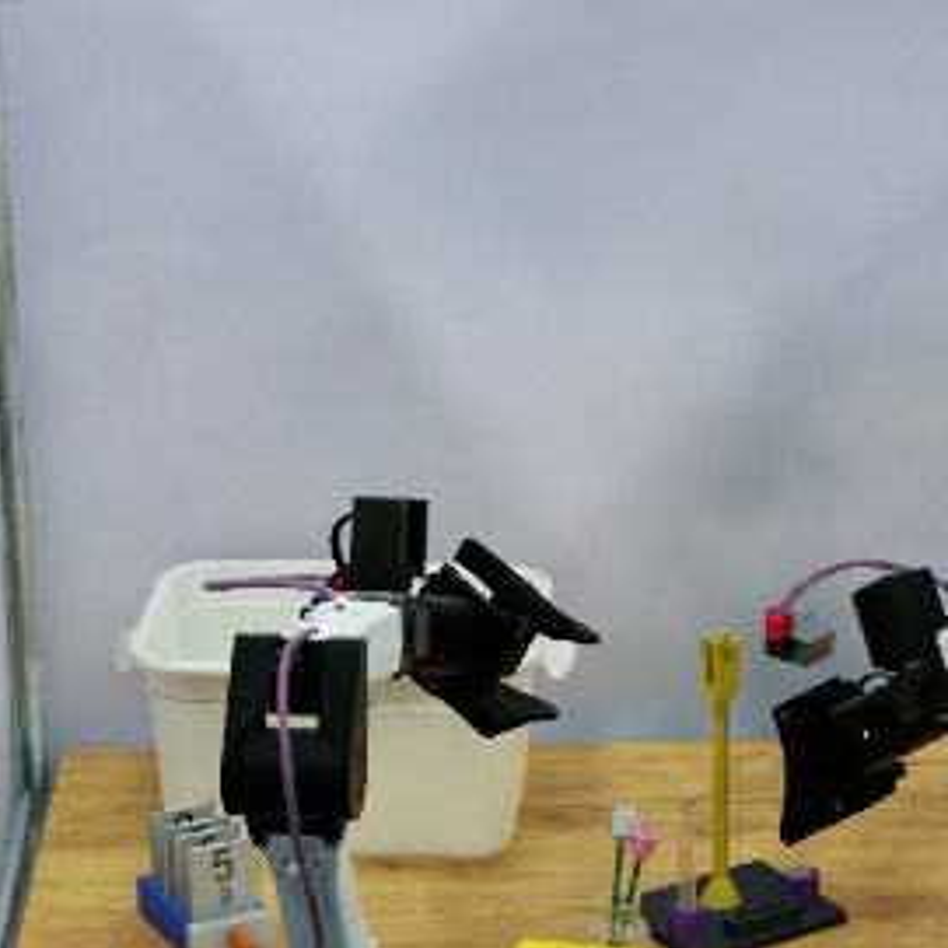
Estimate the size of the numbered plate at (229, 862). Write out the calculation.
True span: about 5.5 cm
Edges: (189, 882), (255, 876)
Apparent span = sqrt((255 - 189)^2 + (882 - 876)^2) = 66 px
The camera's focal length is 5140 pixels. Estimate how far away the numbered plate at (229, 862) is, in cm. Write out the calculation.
Distance = focal length * true span / apparent span = 5140 * 5.5 / 66 = 428.3 cm
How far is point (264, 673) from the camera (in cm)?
350.6
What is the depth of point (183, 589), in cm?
434.4
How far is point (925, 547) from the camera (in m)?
4.331
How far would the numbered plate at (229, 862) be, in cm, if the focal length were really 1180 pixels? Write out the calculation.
Distance = focal length * true span / apparent span = 1180 * 5.5 / 66 = 98.3 cm
